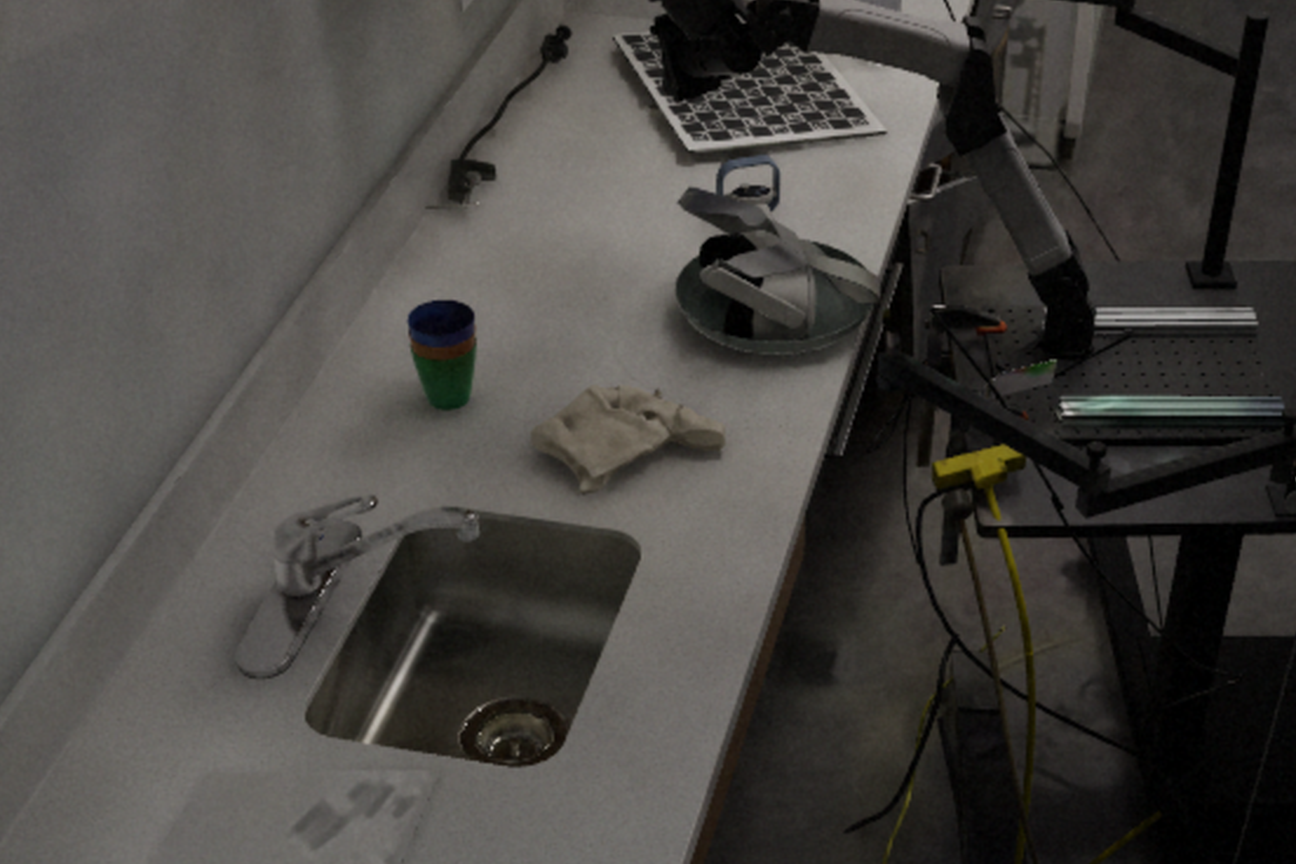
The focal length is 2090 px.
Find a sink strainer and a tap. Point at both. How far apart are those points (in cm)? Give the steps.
Sink strainer: pixel (529, 736), depth ≈ 228.9 cm
Tap: pixel (292, 581), depth ≈ 215.2 cm
Gap across the image ≈ 28.6 cm
Depth gap = 228.9 − 215.2 = 13.7 cm
Total distance = √(gap across the image² + depth gap²) = √(28.6² + 13.7²) = 31.7 cm
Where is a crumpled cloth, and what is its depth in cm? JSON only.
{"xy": [637, 428], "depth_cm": 237.5}
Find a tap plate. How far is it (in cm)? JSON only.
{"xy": [292, 625], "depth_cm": 213.5}
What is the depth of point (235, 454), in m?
2.32
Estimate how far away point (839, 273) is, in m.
2.53
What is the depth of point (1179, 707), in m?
2.95
